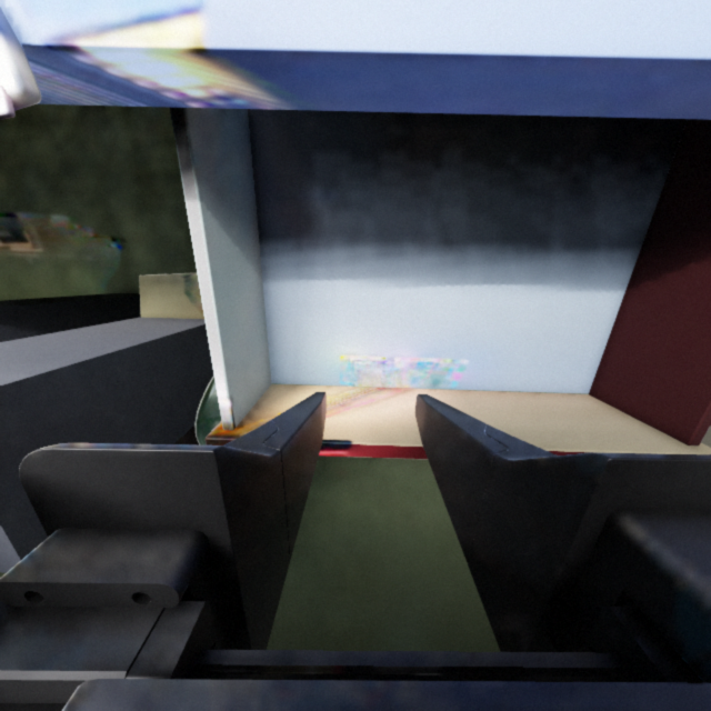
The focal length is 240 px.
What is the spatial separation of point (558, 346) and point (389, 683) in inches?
13.52

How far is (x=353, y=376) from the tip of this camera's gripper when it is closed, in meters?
0.182

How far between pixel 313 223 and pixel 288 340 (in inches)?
4.95

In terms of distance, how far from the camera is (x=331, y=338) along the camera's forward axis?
10.91 inches

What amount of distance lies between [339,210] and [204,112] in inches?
4.57

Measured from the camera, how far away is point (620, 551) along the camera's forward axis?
0.035 metres

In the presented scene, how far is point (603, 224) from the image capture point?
0.778ft

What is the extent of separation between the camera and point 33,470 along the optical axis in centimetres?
3.4

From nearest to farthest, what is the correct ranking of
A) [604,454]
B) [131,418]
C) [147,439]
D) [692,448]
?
[604,454]
[692,448]
[131,418]
[147,439]

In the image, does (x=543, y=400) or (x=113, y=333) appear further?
(x=113, y=333)

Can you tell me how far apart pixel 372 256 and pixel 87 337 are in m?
0.346

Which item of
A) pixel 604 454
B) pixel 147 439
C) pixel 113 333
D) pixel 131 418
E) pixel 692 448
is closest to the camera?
pixel 604 454

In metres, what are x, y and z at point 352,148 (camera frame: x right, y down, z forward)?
(-0.003, -0.190, 0.222)

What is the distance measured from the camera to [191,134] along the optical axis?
14.5 cm

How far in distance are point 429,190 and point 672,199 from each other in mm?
218

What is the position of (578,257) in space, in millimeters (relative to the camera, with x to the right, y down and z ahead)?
(228, -101, 246)

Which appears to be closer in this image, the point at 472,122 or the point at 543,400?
the point at 472,122

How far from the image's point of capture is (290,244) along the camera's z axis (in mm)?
248

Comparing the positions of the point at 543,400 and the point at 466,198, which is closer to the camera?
the point at 466,198

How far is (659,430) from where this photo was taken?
22.3cm

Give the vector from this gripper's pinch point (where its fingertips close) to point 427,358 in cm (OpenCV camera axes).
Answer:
(7.7, -1.9, 17.3)

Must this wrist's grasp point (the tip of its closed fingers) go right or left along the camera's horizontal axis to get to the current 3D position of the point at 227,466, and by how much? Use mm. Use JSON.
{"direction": "left", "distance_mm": 26}

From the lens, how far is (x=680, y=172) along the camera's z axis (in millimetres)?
214

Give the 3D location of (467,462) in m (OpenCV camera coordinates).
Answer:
(0.031, 0.030, 0.067)

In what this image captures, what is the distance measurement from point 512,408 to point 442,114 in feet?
0.942

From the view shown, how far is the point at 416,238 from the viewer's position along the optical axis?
0.244 meters

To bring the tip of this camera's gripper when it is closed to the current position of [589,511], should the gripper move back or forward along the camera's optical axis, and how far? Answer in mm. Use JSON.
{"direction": "back", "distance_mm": 72}
